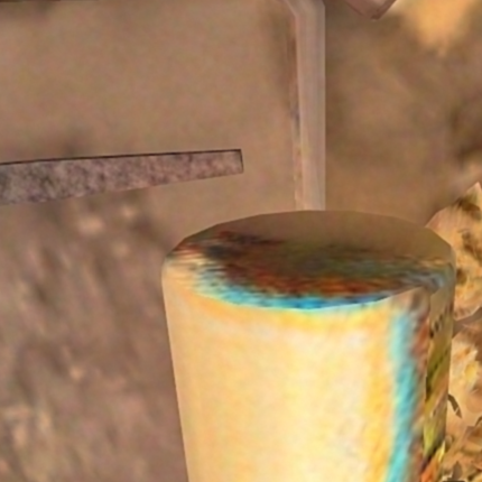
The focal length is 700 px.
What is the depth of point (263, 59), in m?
0.15
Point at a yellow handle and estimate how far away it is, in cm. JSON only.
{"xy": [346, 362], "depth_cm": 9.9}
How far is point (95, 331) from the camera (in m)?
0.18
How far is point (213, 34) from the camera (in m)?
0.15
